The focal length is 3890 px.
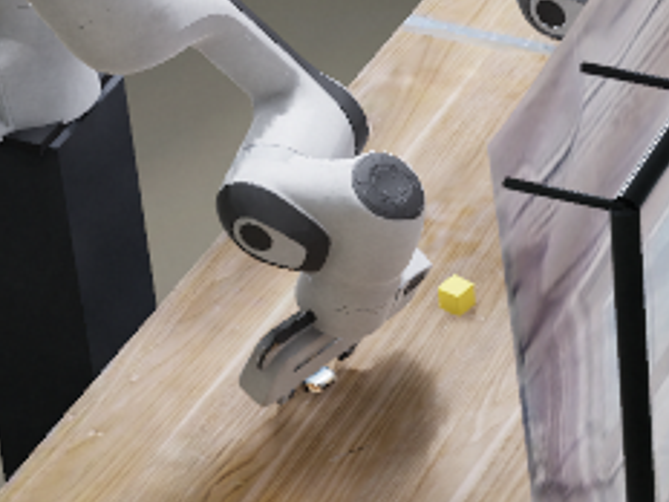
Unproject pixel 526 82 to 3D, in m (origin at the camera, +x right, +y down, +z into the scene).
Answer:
(0.197, -0.173, 3.991)

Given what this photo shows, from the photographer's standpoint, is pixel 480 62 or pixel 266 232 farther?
pixel 480 62

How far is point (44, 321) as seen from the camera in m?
4.132

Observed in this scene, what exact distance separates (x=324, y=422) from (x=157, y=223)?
1810 mm

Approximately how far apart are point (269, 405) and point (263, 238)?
186 millimetres

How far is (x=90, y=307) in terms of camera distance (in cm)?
410.9

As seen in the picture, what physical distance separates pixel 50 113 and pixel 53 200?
0.310 ft

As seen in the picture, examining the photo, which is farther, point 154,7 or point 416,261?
point 416,261

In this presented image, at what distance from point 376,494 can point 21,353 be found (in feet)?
2.621

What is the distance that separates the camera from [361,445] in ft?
11.608

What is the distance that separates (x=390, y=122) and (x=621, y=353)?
57.61 inches

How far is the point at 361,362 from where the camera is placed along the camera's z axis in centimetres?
363.8

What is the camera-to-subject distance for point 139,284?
13.781 ft

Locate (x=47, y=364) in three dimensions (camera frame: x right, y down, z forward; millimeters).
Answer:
(-307, 122, 4170)

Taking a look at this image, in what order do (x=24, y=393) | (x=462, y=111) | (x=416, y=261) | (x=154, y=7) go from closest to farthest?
(x=154, y=7) < (x=416, y=261) < (x=462, y=111) < (x=24, y=393)

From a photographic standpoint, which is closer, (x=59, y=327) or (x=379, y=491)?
(x=379, y=491)

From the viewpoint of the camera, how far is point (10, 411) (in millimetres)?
4241

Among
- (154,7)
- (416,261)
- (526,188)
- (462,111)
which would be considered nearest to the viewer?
(526,188)

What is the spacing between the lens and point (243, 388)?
350.7cm

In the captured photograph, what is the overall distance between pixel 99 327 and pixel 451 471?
2.430ft

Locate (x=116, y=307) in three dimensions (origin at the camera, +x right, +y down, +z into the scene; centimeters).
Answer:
(-23.3, 6.0, 416.3)

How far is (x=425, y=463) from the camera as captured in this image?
3510mm

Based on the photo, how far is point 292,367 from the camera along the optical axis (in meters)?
3.482
